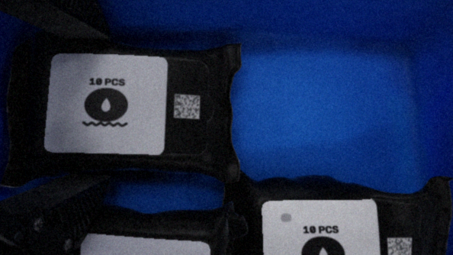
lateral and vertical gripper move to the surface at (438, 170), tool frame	Right 21.3 centimetres, down 4.1 centimetres
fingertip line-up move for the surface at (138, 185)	Right 2.1 centimetres, down 4.8 centimetres
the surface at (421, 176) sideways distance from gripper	Right 20.7 centimetres
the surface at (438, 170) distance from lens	21.3 centimetres
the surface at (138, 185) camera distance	19.9 centimetres
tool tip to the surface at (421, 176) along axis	5.4 centimetres
